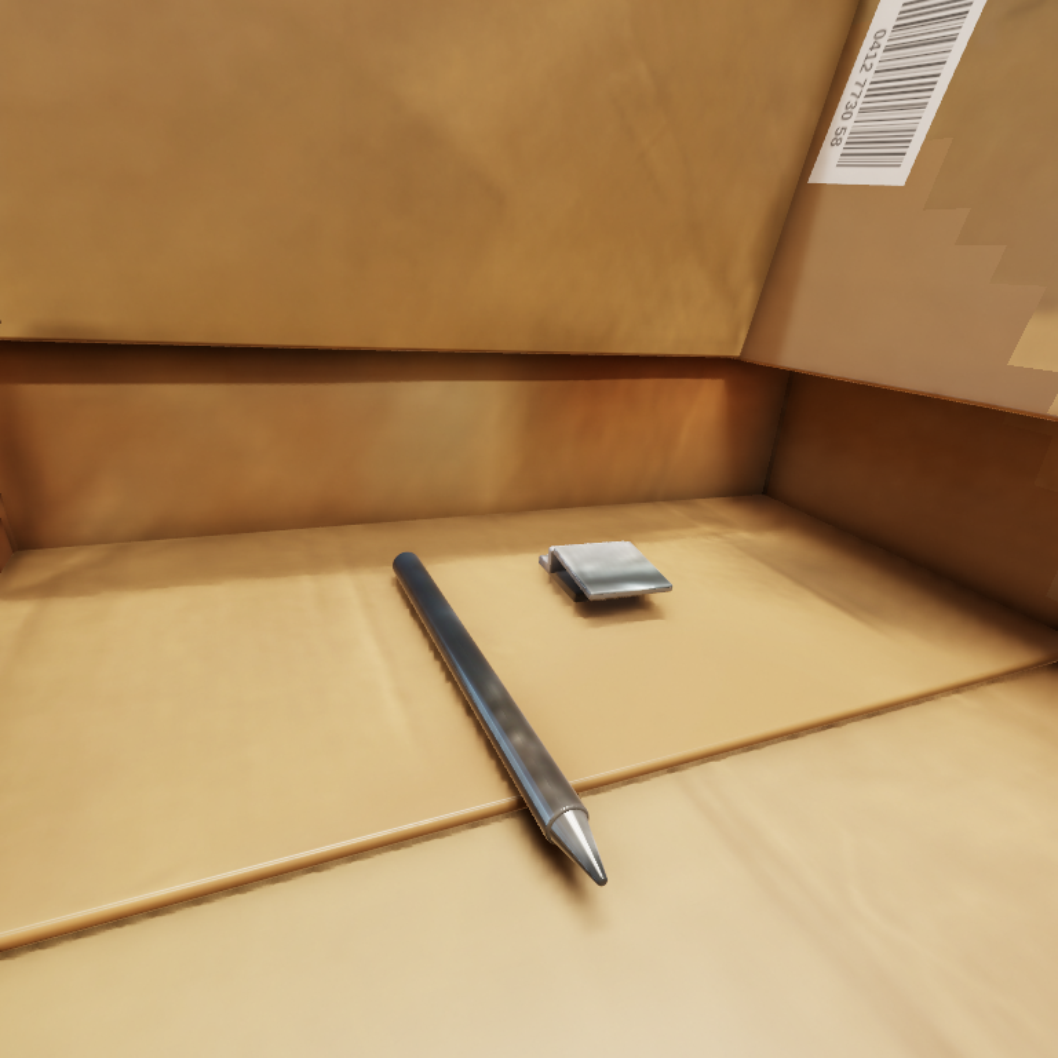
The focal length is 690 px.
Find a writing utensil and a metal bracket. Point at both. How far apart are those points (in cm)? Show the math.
Writing utensil: pixel (482, 689), depth ≈ 17.3 cm
Metal bracket: pixel (586, 573), depth ≈ 23.5 cm
Gap in the image plane ≈ 4.0 cm
Depth gap = 23.5 − 17.3 = 6.2 cm
Distance = √(gap in the image plane² + depth gap²) = √(4.0² + 6.2²) = 7.4 cm
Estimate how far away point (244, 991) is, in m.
0.11
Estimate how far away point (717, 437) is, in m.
0.35
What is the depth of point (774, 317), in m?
0.32
